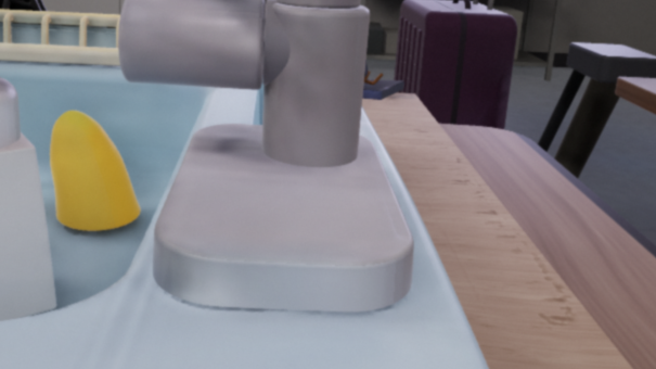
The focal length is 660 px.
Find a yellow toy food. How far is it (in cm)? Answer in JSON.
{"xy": [84, 178], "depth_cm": 26.6}
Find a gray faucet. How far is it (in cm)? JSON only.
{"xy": [197, 41], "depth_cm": 16.4}
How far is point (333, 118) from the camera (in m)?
0.17
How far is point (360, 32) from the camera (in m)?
0.17
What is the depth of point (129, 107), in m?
0.32
